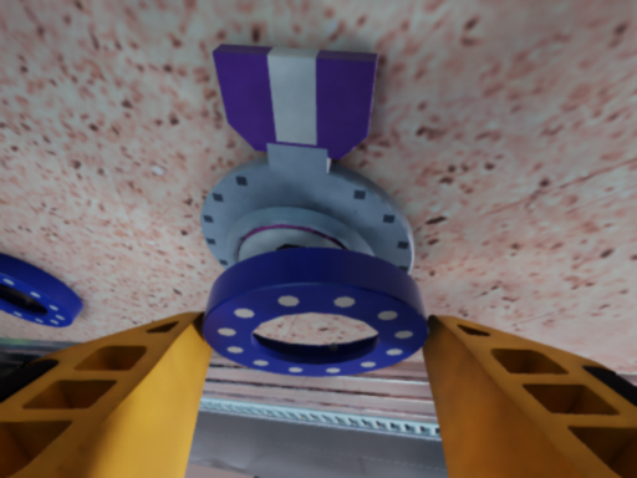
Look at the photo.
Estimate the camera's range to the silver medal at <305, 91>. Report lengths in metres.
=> about 0.071m
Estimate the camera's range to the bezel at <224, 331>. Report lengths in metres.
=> about 0.086m
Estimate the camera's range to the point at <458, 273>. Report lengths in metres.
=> about 0.112m
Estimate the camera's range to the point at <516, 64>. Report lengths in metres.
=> about 0.064m
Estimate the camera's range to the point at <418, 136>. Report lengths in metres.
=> about 0.079m
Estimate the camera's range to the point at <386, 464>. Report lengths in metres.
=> about 0.361m
